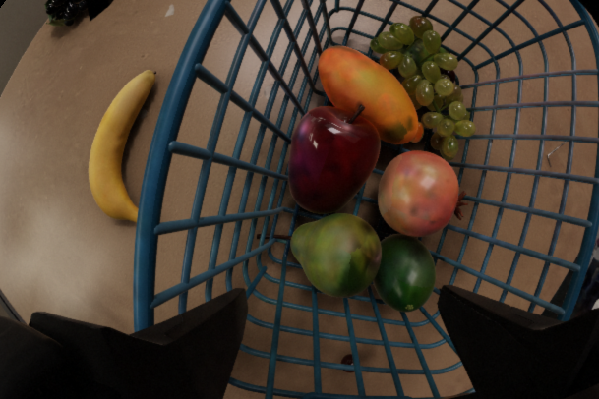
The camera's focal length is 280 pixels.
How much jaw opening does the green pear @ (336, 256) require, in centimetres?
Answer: 6.4 cm
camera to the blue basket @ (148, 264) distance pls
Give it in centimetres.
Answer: 8.5 cm
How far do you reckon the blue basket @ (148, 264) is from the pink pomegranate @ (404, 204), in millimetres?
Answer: 177 mm
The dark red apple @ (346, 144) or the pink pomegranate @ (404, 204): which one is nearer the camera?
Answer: the dark red apple
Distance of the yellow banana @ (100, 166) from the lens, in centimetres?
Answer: 19.2 cm
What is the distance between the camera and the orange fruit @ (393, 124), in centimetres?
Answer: 20.6 cm
